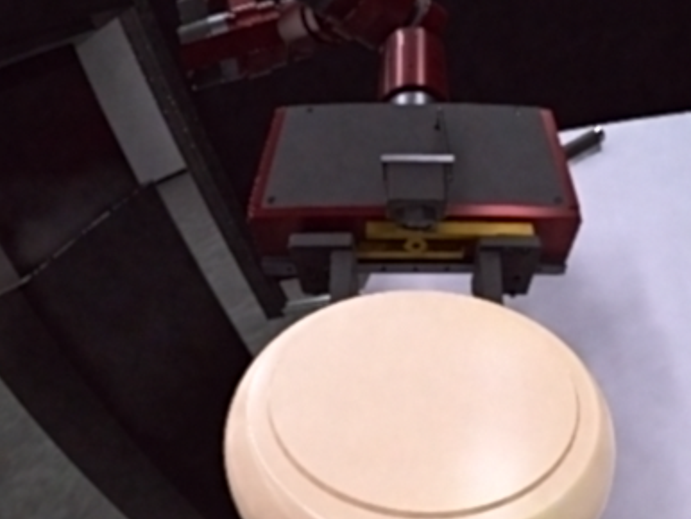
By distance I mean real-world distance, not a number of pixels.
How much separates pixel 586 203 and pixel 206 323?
0.355m

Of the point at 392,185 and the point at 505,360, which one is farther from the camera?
the point at 392,185

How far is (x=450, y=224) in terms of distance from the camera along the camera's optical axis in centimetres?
21.9

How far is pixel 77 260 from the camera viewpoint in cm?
33.2

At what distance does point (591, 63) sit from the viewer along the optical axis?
1185 mm

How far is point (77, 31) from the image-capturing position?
0.349 m

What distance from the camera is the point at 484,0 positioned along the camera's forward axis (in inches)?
48.42

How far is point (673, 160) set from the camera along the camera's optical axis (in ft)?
1.436

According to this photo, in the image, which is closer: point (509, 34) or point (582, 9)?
point (582, 9)

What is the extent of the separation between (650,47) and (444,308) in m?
1.352

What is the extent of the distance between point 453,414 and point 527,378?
0.023 metres

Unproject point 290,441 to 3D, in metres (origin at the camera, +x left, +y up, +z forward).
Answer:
(0.012, -0.039, 0.107)

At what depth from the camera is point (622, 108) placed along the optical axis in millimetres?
1220

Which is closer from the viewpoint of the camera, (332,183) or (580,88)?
(332,183)

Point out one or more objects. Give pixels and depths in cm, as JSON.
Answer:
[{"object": "cream ringed container", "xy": [462, 410], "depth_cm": 11.2}]

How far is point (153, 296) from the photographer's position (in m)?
0.392

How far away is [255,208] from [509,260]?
11.5 centimetres

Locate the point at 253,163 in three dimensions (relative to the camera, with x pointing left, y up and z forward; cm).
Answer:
(30.1, 31.3, 164.6)
